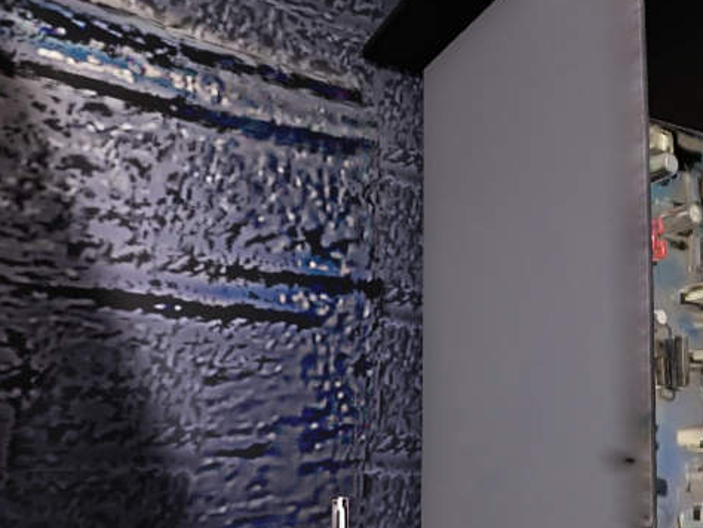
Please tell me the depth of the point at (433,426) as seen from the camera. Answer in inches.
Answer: 7.4 in
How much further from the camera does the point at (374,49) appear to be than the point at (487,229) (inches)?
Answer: 1.5 in
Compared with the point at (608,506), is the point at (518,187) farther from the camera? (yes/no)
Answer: yes
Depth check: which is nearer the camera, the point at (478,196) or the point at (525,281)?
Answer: the point at (525,281)
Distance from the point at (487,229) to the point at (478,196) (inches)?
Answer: 0.5 in
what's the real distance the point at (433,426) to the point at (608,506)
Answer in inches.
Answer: 2.8 in
